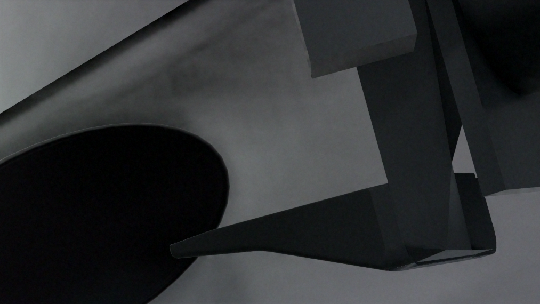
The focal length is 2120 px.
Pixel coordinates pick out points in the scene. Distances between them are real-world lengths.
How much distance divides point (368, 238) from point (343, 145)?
0.147 meters

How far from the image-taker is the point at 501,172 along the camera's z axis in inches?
18.89

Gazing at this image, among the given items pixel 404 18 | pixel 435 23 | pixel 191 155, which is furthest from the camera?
pixel 191 155

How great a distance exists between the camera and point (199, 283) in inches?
24.90

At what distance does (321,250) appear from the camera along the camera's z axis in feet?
1.662

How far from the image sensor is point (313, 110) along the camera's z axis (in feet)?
2.106

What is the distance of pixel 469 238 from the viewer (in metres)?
0.514

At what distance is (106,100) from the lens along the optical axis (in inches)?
25.13

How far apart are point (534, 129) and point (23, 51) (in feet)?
0.598

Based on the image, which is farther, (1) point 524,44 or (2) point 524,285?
(2) point 524,285

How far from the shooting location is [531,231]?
2.102 ft

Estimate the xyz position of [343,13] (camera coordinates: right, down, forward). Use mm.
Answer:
(15, -27, 421)

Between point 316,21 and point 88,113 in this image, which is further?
point 88,113

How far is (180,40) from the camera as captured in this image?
2.108ft

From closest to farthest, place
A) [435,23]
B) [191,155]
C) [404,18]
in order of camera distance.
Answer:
[404,18], [435,23], [191,155]

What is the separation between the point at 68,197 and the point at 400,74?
14.5 centimetres

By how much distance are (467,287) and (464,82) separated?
16.5cm

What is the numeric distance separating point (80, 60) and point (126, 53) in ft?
0.057

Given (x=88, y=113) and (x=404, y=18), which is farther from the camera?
(x=88, y=113)

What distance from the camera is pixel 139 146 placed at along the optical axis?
2.006 ft

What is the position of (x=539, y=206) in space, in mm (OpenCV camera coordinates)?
(81, 16, 642)

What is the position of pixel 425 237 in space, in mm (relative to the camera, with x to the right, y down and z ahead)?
(36, 20, 489)

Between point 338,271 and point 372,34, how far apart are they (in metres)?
0.223
